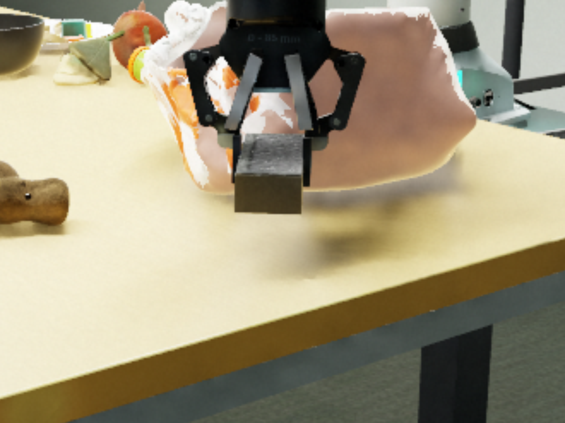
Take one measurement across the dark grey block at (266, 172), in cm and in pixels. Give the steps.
Physical size ≈ 5.0 cm
Edges: (234, 172), (303, 174)
Size in pixels = √((303 - 234)² + (174 - 172)²) = 69 px
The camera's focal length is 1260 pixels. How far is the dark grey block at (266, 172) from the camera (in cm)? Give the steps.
Distance from the camera = focal length · physical size / size in pixels = 1260 · 5.0 / 69 = 91.3 cm
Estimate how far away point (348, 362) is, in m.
0.964
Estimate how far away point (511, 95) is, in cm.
175.2
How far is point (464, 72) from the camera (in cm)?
166.8
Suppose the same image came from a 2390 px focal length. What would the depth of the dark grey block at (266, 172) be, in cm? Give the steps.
Distance from the camera = focal length · physical size / size in pixels = 2390 · 5.0 / 69 = 173.2 cm
